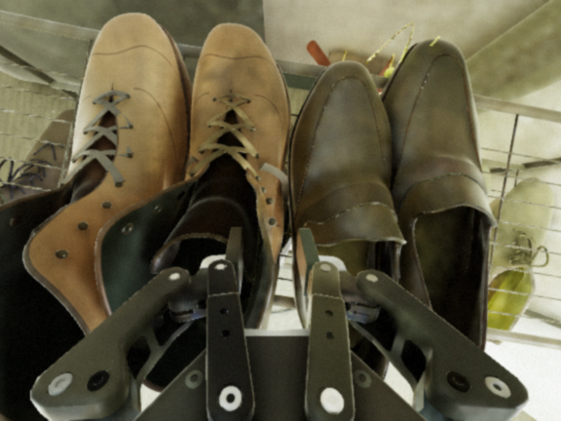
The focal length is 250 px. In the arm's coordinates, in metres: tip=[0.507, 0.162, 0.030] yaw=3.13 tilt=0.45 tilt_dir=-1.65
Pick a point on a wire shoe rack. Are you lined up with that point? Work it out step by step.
Wire shoe rack: pixel (514, 108)
Going straight down, the gripper lands at: (268, 235)
Error right in the picture ≈ 0.301 m
Error up in the picture ≈ 0.141 m
Picture right, in the arm's axes = (cos(yaw), sin(yaw)) = (cos(3.13), sin(3.13)) = (-1.000, 0.012)
Picture up, in the arm's axes = (-sin(yaw), cos(yaw)) = (-0.012, -1.000)
Move = error right × picture right + error up × picture up = 0.301 × (-1.000, 0.012) + 0.141 × (-0.012, -1.000) = (-0.303, -0.137) m
Goal = tip + move = (0.507, 0.162) + (-0.303, -0.137) = (0.204, 0.025) m
Distance to move = √((-0.303)² + (-0.137)²) = 0.333 m
Lined up (within 0.02 m)? 0.333 ≥ 0.02, so no
